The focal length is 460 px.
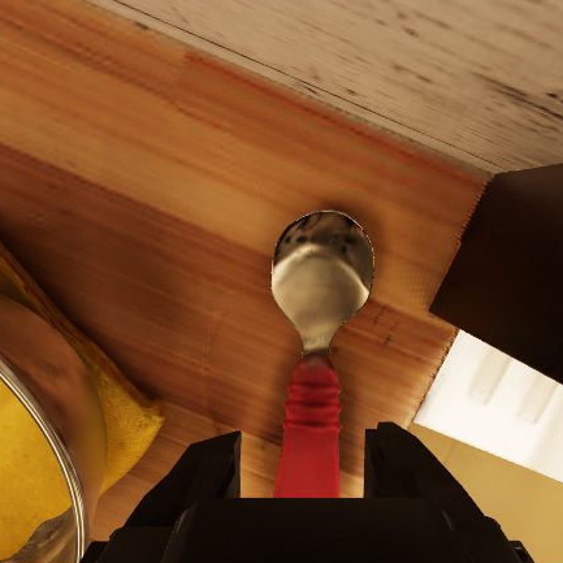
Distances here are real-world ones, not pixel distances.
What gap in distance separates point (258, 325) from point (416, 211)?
63 millimetres

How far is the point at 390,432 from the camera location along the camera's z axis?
11.1 centimetres

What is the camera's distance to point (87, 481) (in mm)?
117

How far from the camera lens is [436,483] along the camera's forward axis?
0.089 meters

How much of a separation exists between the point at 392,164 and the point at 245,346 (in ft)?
0.247

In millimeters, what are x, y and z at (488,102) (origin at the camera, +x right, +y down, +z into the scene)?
(40, -35, 89)

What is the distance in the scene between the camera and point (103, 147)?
0.146m

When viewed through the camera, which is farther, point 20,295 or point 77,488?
point 20,295

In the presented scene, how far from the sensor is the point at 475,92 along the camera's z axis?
87mm

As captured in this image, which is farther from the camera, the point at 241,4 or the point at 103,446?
the point at 103,446

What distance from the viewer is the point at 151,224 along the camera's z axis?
0.490ft

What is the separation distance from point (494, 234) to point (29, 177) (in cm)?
14.1

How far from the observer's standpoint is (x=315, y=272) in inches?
5.74

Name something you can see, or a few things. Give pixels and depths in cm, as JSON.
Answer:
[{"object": "spoon", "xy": [332, 242], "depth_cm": 14.1}]

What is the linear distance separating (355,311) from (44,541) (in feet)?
0.412

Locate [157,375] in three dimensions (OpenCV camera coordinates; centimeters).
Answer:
(-4.1, 3.2, 15.7)

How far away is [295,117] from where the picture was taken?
143 millimetres

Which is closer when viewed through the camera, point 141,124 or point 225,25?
point 225,25
